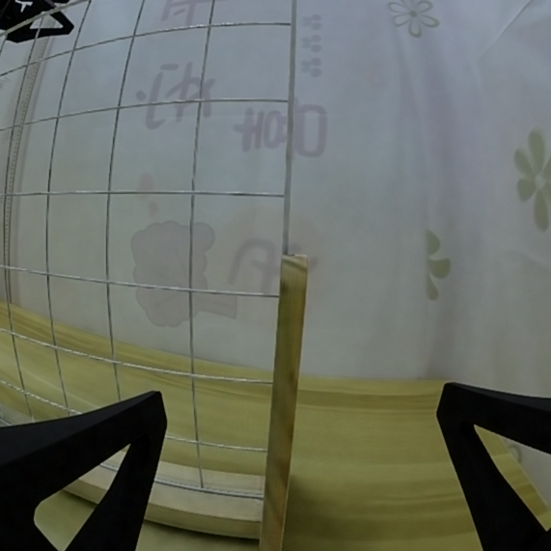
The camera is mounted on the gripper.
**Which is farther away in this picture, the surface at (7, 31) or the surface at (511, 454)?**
The surface at (511, 454)

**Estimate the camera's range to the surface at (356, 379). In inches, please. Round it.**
17 inches

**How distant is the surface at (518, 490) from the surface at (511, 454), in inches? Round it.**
2 inches

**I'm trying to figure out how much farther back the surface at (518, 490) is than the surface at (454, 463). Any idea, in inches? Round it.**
4 inches

